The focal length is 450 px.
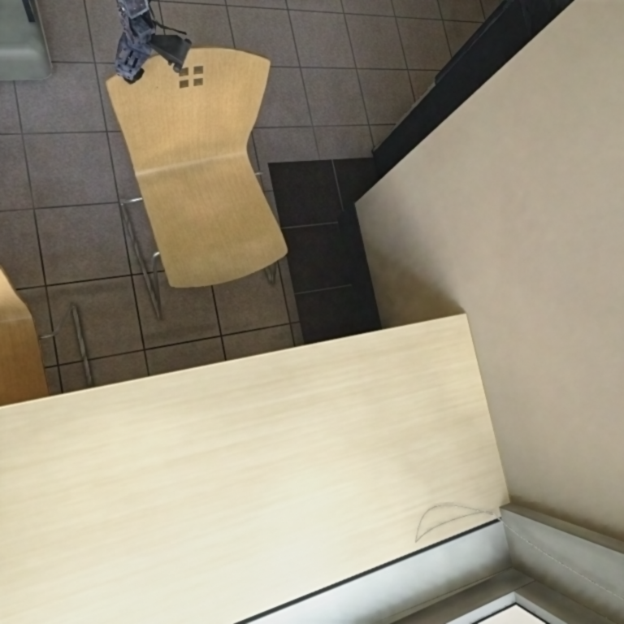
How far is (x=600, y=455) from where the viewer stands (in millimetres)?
1004

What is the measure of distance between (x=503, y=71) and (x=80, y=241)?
1.53 metres

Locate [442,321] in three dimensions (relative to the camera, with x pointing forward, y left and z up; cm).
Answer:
(132.0, -38.4, -2.8)

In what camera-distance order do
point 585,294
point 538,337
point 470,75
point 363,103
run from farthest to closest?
point 363,103, point 470,75, point 538,337, point 585,294

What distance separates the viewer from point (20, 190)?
1.69m

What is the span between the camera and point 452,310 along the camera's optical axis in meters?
1.41

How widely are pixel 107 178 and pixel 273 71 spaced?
3.008ft

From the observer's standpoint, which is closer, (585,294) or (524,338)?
(585,294)

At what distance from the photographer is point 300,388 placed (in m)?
1.16

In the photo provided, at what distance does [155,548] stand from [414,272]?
3.712 feet

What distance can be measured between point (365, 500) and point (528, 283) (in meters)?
0.69

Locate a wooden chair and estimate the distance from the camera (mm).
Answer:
(184,145), 1386 mm

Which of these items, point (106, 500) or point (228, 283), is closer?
point (106, 500)

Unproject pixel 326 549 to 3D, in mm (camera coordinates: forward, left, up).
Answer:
(1117, -35, -592)

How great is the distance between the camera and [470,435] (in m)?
1.29

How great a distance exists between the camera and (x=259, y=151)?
201.2cm

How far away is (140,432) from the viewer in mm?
1023

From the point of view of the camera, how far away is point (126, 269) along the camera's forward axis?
5.782 feet
